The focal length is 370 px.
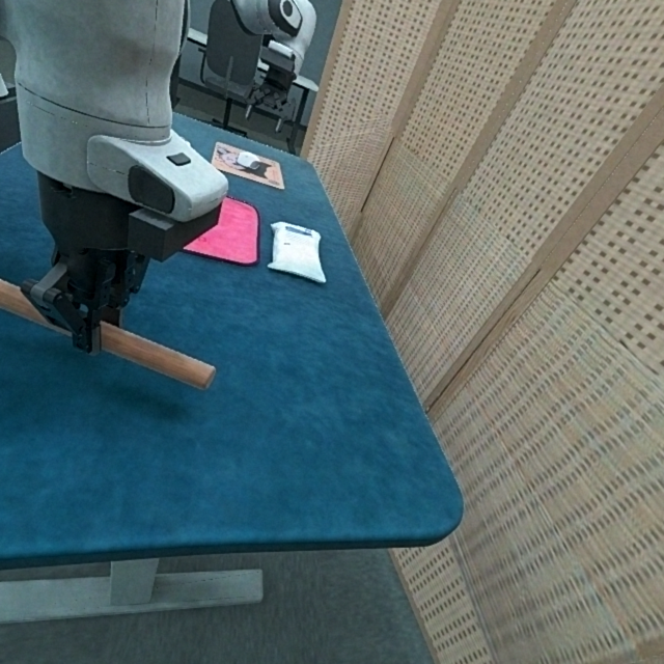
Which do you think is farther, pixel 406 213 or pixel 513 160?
pixel 406 213

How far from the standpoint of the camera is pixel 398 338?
122.2 cm

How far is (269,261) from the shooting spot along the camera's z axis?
712mm

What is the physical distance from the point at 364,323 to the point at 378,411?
20.4 centimetres

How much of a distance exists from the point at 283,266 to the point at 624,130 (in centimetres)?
62.9

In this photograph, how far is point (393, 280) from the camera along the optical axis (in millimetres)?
1337

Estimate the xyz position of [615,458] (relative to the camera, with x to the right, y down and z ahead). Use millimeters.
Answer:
(456, 202, 595)

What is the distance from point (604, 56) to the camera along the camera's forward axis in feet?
2.311

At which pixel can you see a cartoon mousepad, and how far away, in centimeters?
(268, 171), 112.7 centimeters

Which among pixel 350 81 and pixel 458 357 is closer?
pixel 458 357

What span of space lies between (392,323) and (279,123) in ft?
2.335

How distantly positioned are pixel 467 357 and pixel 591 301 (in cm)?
28.8

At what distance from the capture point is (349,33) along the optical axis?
50.72 inches

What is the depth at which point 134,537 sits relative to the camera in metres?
0.294

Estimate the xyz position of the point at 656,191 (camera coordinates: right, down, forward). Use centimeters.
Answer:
(50.3, -21.8, 57.5)

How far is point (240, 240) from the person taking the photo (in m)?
0.722

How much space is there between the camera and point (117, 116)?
8.80 inches

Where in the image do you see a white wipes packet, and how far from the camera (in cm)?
[289,242], 73.6 cm

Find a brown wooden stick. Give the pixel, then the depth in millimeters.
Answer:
(181, 364), 360 millimeters
